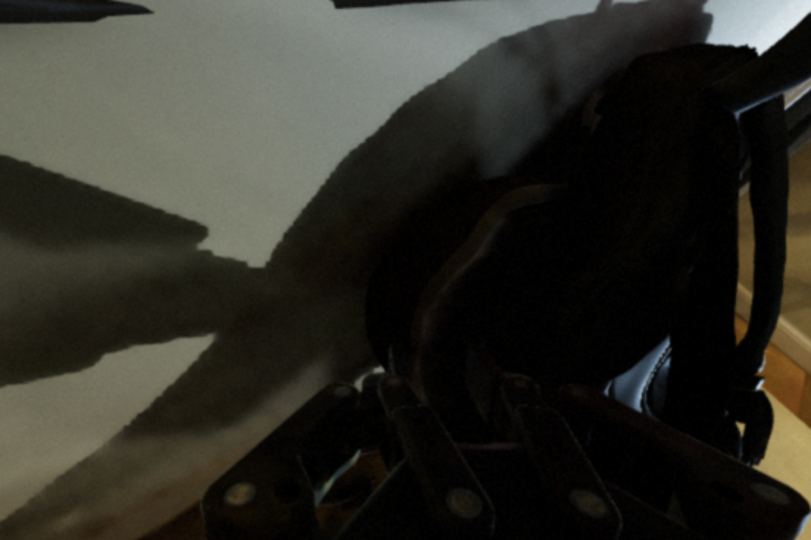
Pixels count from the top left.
The side-to-side move that centers the gripper on point column 423, row 252 is 0.007 m left.
The side-to-side move that centers the gripper on point column 212, row 433 is 0.147 m left.
The side-to-side move that centers the gripper on point column 436, row 303 is 0.023 m right.
To point right at point column 212, row 433, the image-frame shift for the gripper is down.
For the fingertips to be even with point column 423, row 252, the arm must advance 0.005 m.
For the fingertips to be even with point column 212, row 433, the arm must advance 0.054 m.
